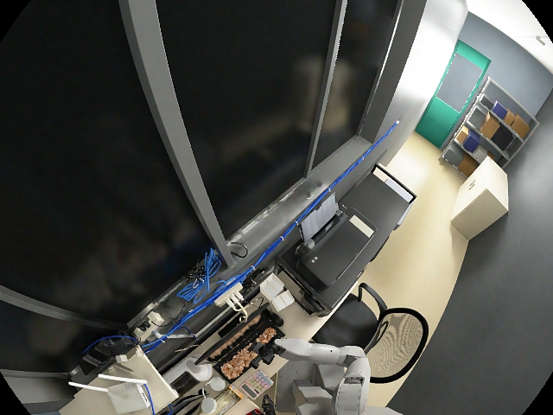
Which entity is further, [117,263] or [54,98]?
[117,263]

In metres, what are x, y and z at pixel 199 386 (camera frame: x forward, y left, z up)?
(0.958, 0.459, -1.058)

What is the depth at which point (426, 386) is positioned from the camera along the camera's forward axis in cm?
116.1

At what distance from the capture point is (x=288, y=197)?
952 mm

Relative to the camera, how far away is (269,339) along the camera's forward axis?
1.100 metres

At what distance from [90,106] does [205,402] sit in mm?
1179

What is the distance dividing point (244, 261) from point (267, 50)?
675mm

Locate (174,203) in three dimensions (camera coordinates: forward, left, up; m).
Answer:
(0.488, 0.241, 0.009)

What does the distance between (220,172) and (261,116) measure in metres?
0.176

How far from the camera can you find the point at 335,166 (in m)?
1.064

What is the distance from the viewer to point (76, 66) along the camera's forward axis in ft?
0.514

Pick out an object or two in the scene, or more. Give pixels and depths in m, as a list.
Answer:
- black metal rack [374,197]: 1.261 m
- black printer [333,244]: 0.952 m
- white router [134,392]: 0.431 m
- pink calculator [252,391]: 0.958 m

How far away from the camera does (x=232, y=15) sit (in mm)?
270

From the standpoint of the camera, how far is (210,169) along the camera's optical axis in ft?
1.682

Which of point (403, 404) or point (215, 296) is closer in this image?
point (215, 296)

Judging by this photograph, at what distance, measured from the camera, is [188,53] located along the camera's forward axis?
275mm

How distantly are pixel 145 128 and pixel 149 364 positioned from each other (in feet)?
2.380

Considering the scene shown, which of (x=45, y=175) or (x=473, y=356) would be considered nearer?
(x=45, y=175)
